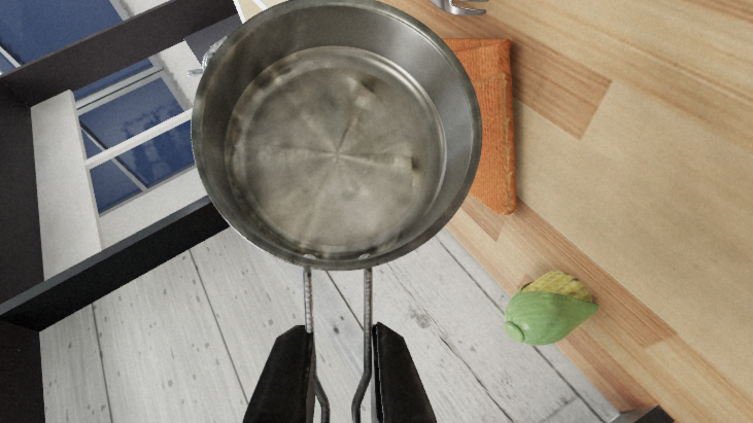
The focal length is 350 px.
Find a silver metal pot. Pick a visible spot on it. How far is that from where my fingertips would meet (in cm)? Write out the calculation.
Where the fingertips would meet: pixel (340, 342), depth: about 12.3 cm
Silver metal pot: pixel (310, 105), depth: about 14.7 cm
Ahead = object depth - fingertip depth = 14.7 - 12.3 = 2.4 cm
Right of the fingertips: about -1.3 cm
Down from the fingertips: about -9.1 cm
Distance = sqrt(ahead^2 + right^2 + down^2) = sqrt(2.4^2 + (-1.3)^2 + (-9.1)^2) = 9.5 cm
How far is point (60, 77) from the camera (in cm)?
57.9
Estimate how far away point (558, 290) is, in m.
0.204
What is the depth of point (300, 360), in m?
0.105
